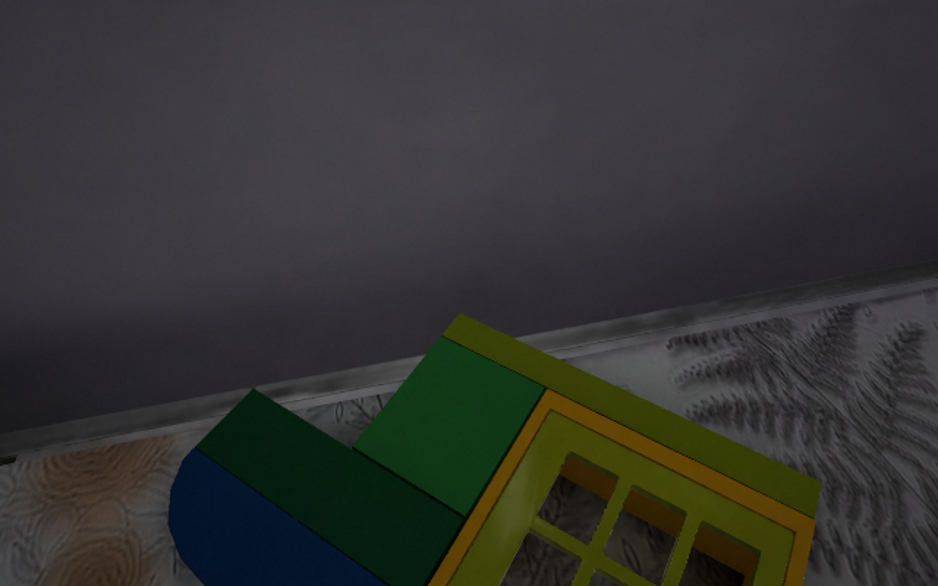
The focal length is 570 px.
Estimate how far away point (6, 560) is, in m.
0.150
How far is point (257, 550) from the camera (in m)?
0.120
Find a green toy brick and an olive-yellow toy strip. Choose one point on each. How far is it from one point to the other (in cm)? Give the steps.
Green toy brick: at (450, 416), depth ≈ 14.0 cm
Olive-yellow toy strip: at (796, 494), depth ≈ 12.5 cm
Offset in the image plane ≈ 7.8 cm
Depth offset = 14.0 - 12.5 = 1.5 cm
Distance = sqrt(offset in the image plane^2 + depth offset^2) = sqrt(7.8^2 + 1.5^2) = 7.9 cm
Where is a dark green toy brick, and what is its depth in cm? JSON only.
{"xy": [334, 500], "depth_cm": 12.7}
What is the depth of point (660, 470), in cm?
13.0
